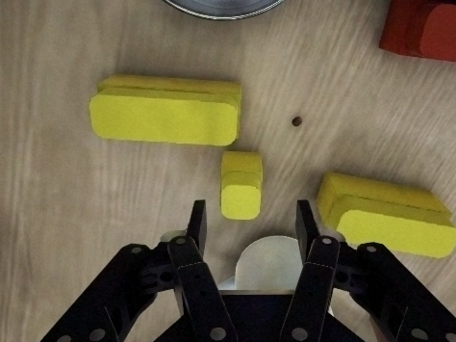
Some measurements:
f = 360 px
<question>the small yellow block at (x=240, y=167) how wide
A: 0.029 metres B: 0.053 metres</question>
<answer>A</answer>
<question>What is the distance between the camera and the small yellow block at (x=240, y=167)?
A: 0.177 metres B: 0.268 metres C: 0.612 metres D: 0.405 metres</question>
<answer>B</answer>
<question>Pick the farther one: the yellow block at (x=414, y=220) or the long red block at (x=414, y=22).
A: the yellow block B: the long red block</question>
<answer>A</answer>
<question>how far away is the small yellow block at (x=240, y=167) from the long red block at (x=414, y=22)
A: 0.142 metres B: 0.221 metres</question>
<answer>A</answer>
